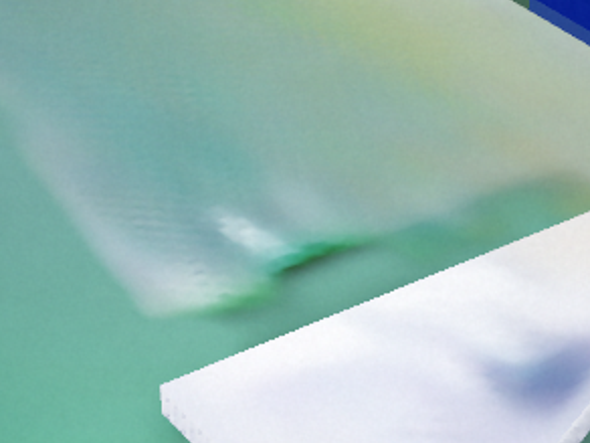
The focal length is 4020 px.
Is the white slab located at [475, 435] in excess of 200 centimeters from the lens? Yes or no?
no
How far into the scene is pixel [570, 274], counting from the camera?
roughly 104.6 centimeters
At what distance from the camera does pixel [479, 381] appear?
roughly 100.1 centimeters
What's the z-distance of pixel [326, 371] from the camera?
roughly 100.8 centimeters
